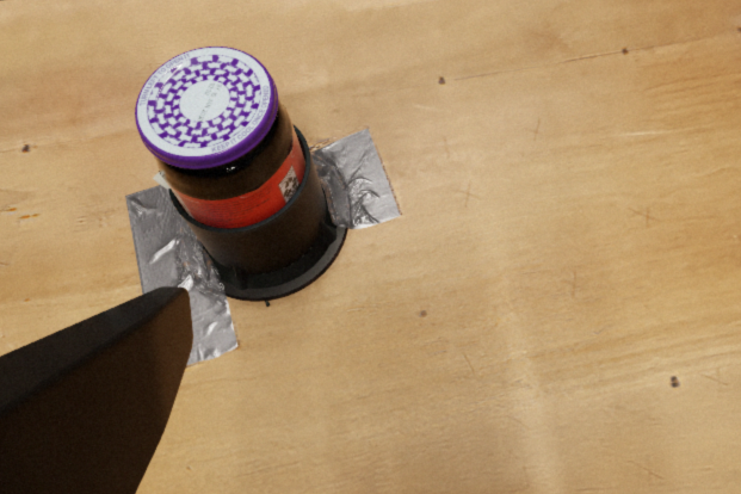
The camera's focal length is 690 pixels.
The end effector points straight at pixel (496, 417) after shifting 3.5 cm to the right and 18.5 cm down.
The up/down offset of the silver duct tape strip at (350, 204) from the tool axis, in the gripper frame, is 9.8 cm down.
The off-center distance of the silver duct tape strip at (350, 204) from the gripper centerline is 5.1 cm to the left.
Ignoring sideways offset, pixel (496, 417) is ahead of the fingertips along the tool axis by 22.4 cm.
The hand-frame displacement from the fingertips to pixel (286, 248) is 8.3 cm to the left, 10.7 cm down and 26.7 cm forward.
